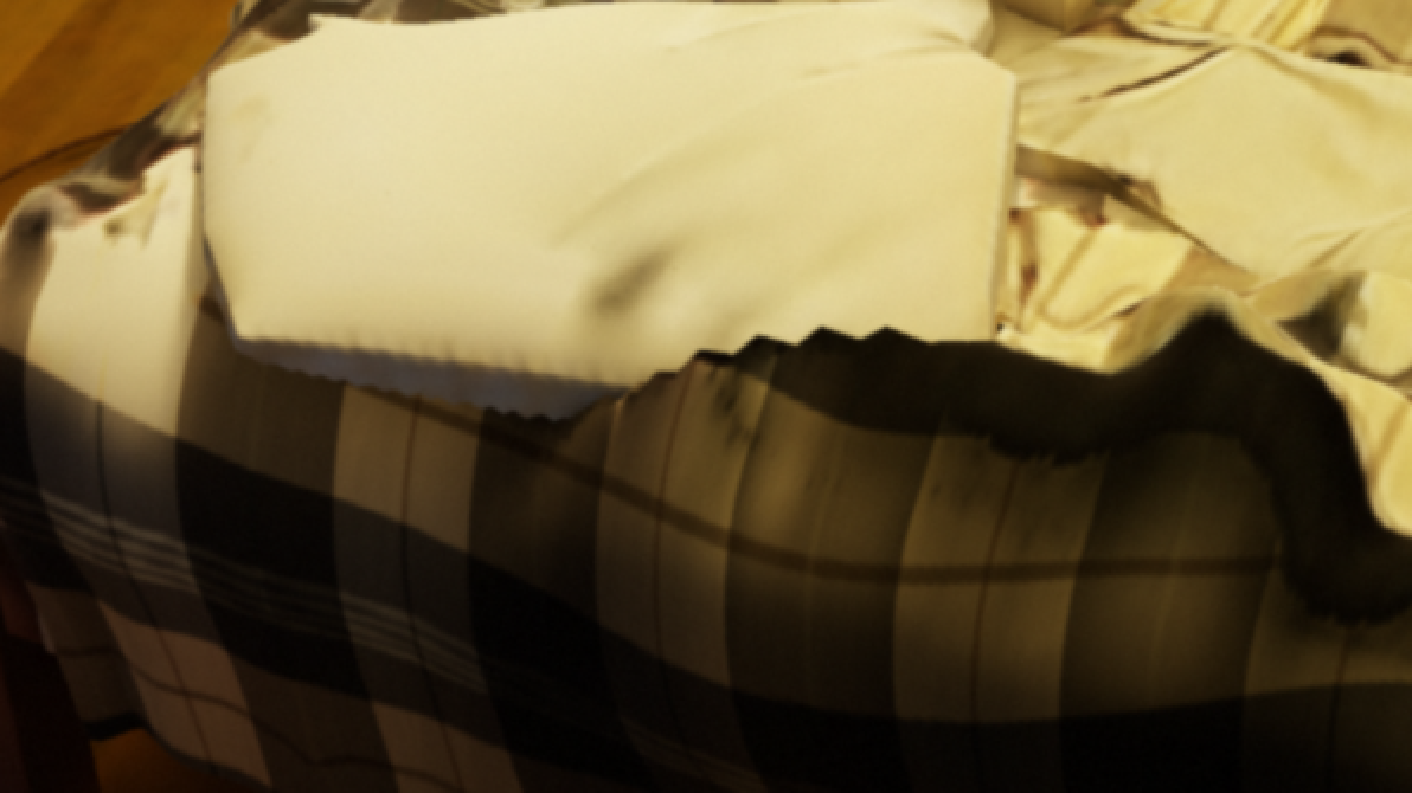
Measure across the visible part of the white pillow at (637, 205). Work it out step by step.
Actual size ≈ 57.7 cm
Edges: (201, 230), (1011, 185)
Size in the image = √((1011 - 201)² + (230 - 185)²) = 811 px
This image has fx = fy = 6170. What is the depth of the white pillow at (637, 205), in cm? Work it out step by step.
Distance = focal length · actual size / size in the image = 6170 · 57.7 / 811 = 439.0 cm
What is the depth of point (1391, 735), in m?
4.005
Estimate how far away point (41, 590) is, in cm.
462.7
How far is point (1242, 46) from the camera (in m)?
4.562
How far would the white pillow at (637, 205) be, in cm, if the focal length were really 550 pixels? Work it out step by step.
Distance = focal length · actual size / size in the image = 550 · 57.7 / 811 = 39.1 cm
